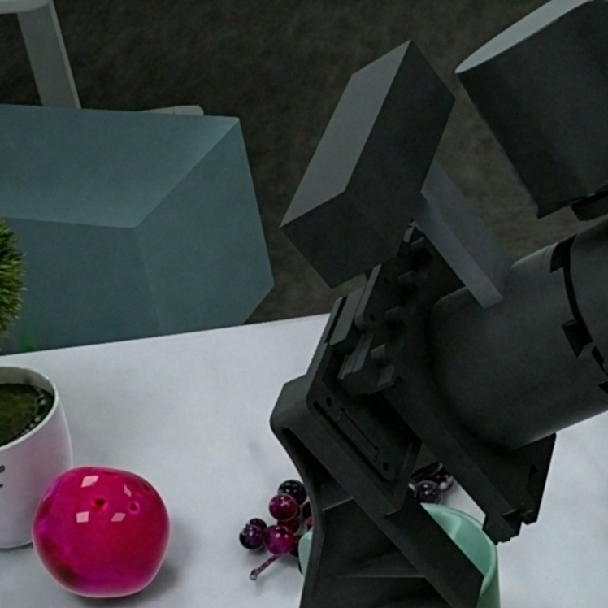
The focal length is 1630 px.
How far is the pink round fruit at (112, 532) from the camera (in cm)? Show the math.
Real span ≈ 7.8 cm
Edges: (31, 532), (169, 532)
Apparent span = 169 - 31 = 138 px
Distance = focal length · real span / apparent span = 1630 · 7.8 / 138 = 92.1 cm
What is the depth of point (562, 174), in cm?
47.9
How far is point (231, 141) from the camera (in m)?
2.442
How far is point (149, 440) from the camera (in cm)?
108.2
